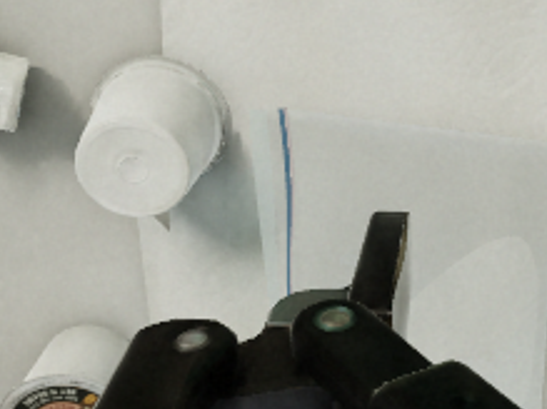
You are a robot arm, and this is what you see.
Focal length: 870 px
(1) Which object has the greater depth, point (x=101, y=268) or point (x=403, y=33)?
Solution: point (x=101, y=268)
(2) Find the distance between the white paper towel seen at (x=345, y=46) and the camera. No need to be exact.
Solution: 33 cm
(3) Compute the depth of point (x=83, y=295) in camera coordinates. No need to be exact.
Solution: 38 cm
(4) what is distance of point (x=338, y=320) to the camera
No need to be exact.
Solution: 12 cm
(5) please estimate depth for point (x=545, y=397)
No need to be exact.
Solution: 39 cm
(6) Tell me the distance from the camera to point (x=305, y=330). No need to be exact.
Solution: 12 cm
